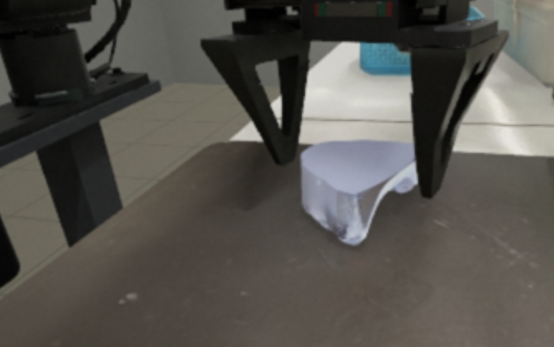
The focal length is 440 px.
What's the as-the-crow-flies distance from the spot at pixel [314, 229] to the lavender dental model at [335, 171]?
33 mm.

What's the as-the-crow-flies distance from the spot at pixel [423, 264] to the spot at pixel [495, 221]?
52 mm.

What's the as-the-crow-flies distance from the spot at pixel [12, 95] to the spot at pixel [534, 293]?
426 mm.

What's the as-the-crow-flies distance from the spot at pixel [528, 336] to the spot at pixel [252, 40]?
173 mm.

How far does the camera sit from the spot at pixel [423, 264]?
187 mm.

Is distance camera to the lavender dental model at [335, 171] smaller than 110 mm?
No.

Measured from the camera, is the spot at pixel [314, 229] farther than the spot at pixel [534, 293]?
Yes.

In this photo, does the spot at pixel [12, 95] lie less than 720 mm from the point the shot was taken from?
Yes.

